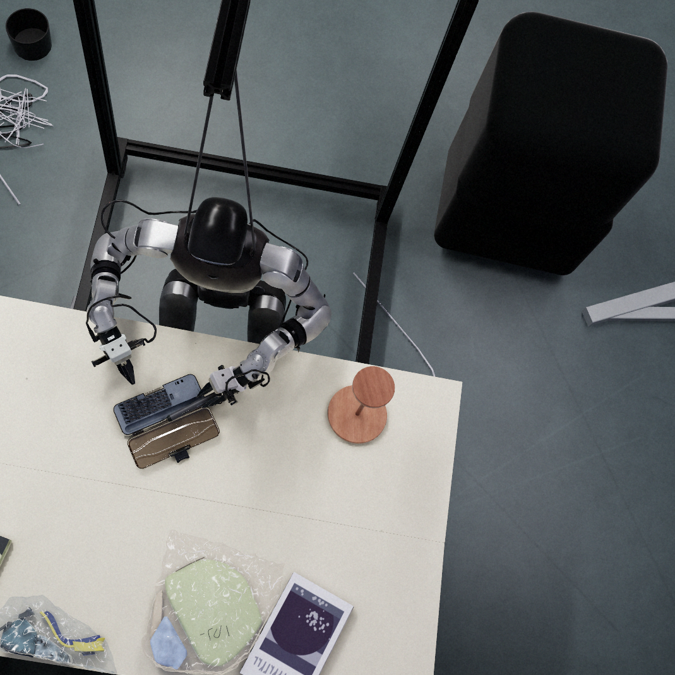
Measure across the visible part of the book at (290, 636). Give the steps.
Real span ≈ 15.5 cm
Opposite edges: (265, 623), (328, 657)
Apparent span = √((328 - 265)² + (657 - 623)²) = 72 px
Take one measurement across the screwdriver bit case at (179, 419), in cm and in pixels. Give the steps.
Real span ≈ 20.4 cm
Opposite edges: (127, 441), (208, 407)
Apparent span = √((208 - 127)² + (441 - 407)²) = 88 px
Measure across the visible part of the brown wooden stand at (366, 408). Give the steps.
Real span ≈ 13.3 cm
Opposite edges: (345, 387), (384, 426)
Apparent span = √((384 - 345)² + (426 - 387)²) = 55 px
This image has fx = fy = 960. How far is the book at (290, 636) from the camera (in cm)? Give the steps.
Depth = focal length · real span / apparent span = 960 · 15.5 / 72 = 206.7 cm
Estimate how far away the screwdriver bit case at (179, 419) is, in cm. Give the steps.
Depth = focal length · real span / apparent span = 960 · 20.4 / 88 = 222.5 cm
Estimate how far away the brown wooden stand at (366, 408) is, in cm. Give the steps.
Depth = focal length · real span / apparent span = 960 · 13.3 / 55 = 232.1 cm
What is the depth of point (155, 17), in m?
3.565
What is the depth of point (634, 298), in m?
3.329
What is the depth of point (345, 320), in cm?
323.8
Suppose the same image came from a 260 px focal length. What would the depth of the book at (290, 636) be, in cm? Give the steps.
Depth = focal length · real span / apparent span = 260 · 15.5 / 72 = 56.0 cm
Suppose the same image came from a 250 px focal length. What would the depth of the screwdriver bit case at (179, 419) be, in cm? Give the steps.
Depth = focal length · real span / apparent span = 250 · 20.4 / 88 = 58.0 cm
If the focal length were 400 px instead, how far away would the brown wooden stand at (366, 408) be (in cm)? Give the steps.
Depth = focal length · real span / apparent span = 400 · 13.3 / 55 = 96.7 cm
